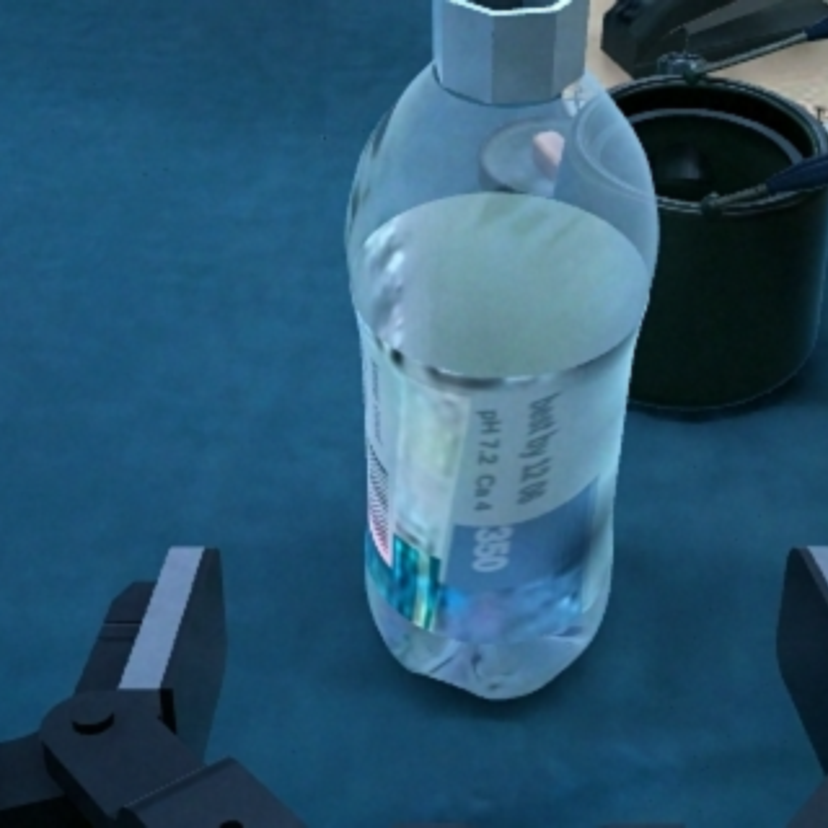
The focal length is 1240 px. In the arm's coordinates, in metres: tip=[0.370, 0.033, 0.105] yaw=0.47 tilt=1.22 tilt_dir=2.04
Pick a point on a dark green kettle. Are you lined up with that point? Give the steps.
Dark green kettle: pixel (705, 166)
Where the gripper would land if it went straight down: below the image
Error right in the image ≈ 0.076 m
Error up in the image ≈ 0.215 m
Image right, in the arm's axes = (cos(yaw), sin(yaw)) = (cos(0.47), sin(0.47)) = (0.892, 0.453)
Image up, in the arm's axes = (-sin(yaw), cos(yaw)) = (-0.453, 0.892)
Move = error right * image right + error up * image up = 0.076 * (0.892, 0.453) + 0.215 * (-0.453, 0.892) = (-0.030, 0.226) m
New position = tip + move = (0.370, 0.033) + (-0.030, 0.226) = (0.340, 0.259) m
Length of the move = sqrt((-0.030)^2 + 0.226^2) = 0.228 m
Lined up (within 0.02 m)? 0.228 >= 0.02, so no
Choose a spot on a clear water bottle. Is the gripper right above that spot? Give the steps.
Clear water bottle: pixel (529, 366)
Where the gripper would land if it went straight down: below the image
Error right in the image ≈ 0.007 m
Error up in the image ≈ 0.039 m
Image right, in the arm's axes = (cos(yaw), sin(yaw)) = (cos(0.47), sin(0.47)) = (0.892, 0.453)
Image up, in the arm's axes = (-sin(yaw), cos(yaw)) = (-0.453, 0.892)
Move = error right * image right + error up * image up = 0.007 * (0.892, 0.453) + 0.039 * (-0.453, 0.892) = (-0.011, 0.038) m
New position = tip + move = (0.370, 0.033) + (-0.011, 0.038) = (0.359, 0.071) m
Length of the move = sqrt((-0.011)^2 + 0.038^2) = 0.040 m
Lined up (within 0.02 m)? 0.040 >= 0.02, so no
